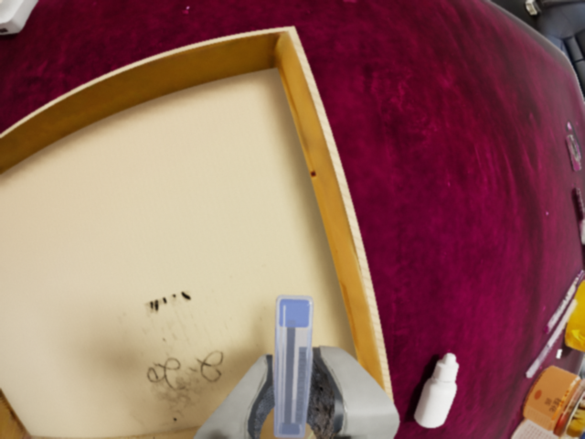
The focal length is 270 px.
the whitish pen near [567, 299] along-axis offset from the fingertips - 2.8 inches
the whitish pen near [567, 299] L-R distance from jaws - Right 14.2 inches
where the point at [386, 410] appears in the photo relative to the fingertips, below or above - Below
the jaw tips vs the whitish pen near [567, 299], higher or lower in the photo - Lower
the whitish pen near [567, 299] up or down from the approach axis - Down
